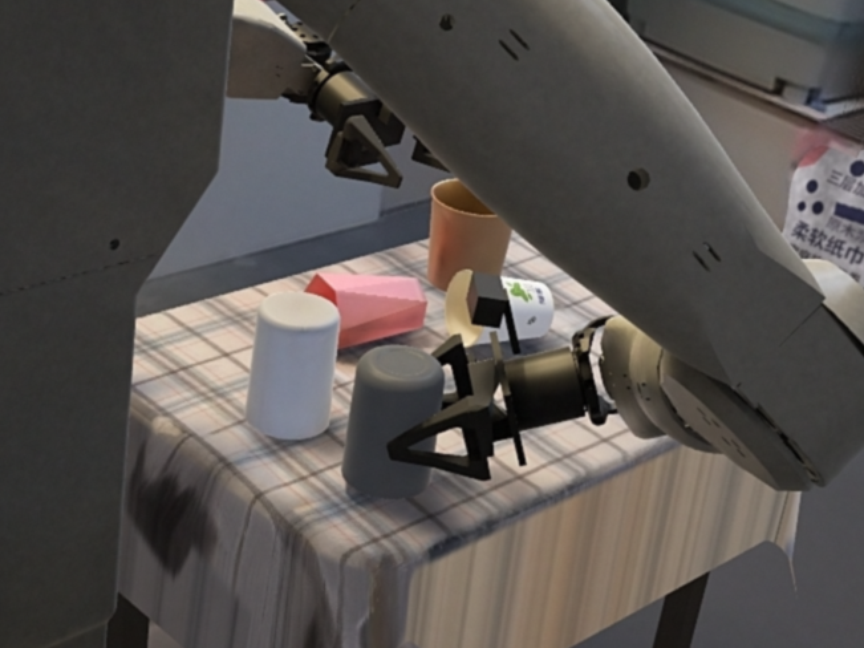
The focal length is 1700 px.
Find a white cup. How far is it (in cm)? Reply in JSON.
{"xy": [295, 412], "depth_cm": 139.0}
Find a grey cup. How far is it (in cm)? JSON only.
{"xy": [382, 401], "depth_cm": 128.6}
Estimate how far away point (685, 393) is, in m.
0.894
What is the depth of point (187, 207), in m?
1.115
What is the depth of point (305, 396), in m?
1.386
